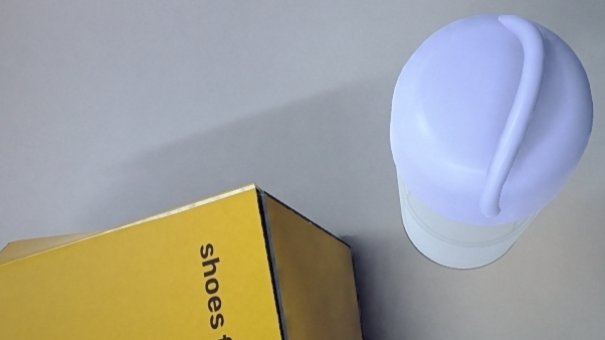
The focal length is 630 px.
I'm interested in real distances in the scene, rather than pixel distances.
Between point (298,231) and point (258,287), the distance is 4 cm.
From the look of it, point (0,295) is 27 cm from the camera.
Relative to the camera, point (253,28) sits at a depth of 38 cm.
The distance from point (253,28) to point (155,141) is 9 cm.
In camera coordinates, point (298,231) has a depth of 29 cm.
The camera sees point (258,287) at a depth of 26 cm.
